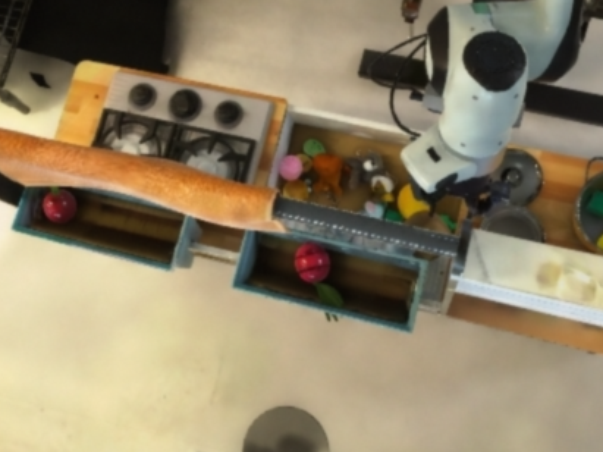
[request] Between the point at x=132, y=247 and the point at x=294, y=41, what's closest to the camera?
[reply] the point at x=132, y=247
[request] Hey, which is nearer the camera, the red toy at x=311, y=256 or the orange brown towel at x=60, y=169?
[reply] the orange brown towel
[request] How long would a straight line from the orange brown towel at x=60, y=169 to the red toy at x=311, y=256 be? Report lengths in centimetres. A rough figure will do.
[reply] 40 cm
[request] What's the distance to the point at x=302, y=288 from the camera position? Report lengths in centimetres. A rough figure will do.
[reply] 108 cm
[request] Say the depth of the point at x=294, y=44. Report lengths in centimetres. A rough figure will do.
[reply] 189 cm
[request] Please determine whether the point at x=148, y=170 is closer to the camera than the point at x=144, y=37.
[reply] yes
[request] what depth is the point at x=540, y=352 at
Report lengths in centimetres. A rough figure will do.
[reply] 168 cm
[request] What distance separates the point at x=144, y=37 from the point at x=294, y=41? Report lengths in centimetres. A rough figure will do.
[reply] 39 cm
